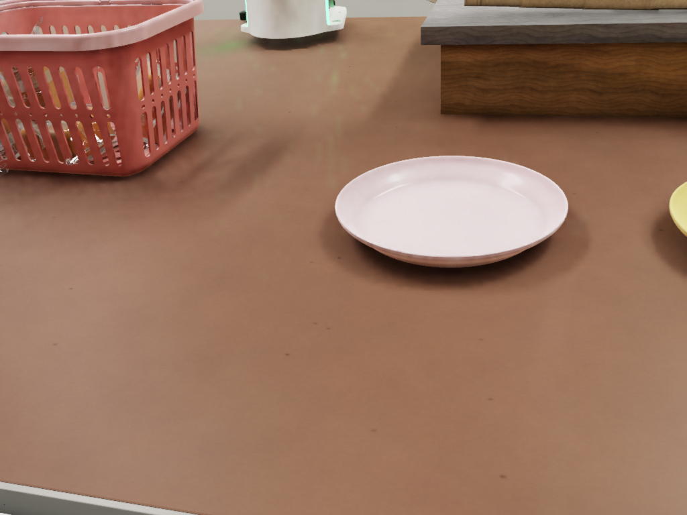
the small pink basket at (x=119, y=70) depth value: 65.8 cm
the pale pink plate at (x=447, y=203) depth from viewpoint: 60.9 cm
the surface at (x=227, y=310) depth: 49.3 cm
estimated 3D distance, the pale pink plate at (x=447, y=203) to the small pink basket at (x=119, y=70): 33.8 cm
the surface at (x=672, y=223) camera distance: 55.9 cm
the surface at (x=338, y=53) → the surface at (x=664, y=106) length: 53.3 cm
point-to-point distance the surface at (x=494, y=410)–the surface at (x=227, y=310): 20.4 cm
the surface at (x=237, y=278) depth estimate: 53.0 cm
